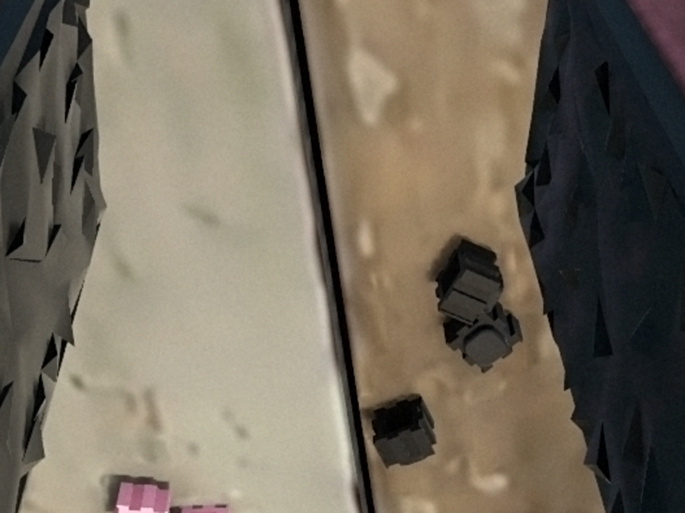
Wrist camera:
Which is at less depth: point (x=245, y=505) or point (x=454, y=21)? point (x=454, y=21)
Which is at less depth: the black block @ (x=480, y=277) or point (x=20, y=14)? point (x=20, y=14)
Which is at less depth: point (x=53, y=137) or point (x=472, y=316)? point (x=53, y=137)
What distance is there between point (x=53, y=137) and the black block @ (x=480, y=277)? 98 mm
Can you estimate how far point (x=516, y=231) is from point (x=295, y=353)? 36 mm
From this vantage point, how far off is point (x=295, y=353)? 179 mm
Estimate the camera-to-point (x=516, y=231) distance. 169 mm
